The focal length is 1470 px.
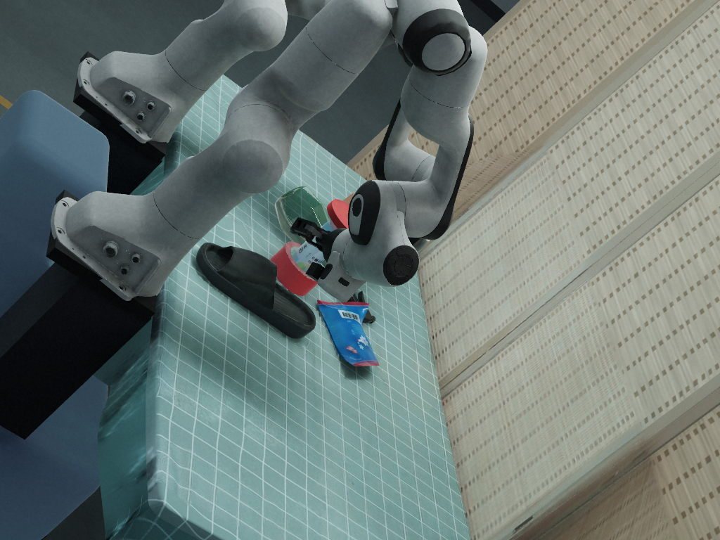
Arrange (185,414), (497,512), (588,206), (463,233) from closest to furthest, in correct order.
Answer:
(185,414) → (497,512) → (588,206) → (463,233)

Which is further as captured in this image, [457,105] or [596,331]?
[596,331]

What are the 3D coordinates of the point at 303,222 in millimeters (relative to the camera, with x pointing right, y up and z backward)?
(-102, 86, -2663)

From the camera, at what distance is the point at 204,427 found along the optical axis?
2351 millimetres

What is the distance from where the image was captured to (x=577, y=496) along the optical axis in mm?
2620

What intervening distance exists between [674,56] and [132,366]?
1.42 m

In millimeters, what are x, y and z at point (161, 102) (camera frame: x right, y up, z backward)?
(-376, 317, -2785)

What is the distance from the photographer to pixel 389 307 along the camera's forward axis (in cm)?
318.0

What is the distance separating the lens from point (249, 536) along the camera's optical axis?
224.7 centimetres

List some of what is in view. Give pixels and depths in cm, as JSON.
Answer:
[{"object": "black slipper", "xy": [294, 319], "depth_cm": 274.2}]

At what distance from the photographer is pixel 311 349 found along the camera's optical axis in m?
2.79

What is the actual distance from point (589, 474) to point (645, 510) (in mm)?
161

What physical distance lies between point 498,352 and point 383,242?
2.230 ft

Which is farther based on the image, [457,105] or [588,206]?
[588,206]

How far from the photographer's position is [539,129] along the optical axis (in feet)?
11.16

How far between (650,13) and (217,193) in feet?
4.58

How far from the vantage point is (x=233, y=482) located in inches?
90.92

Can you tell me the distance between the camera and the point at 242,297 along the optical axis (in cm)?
268.9
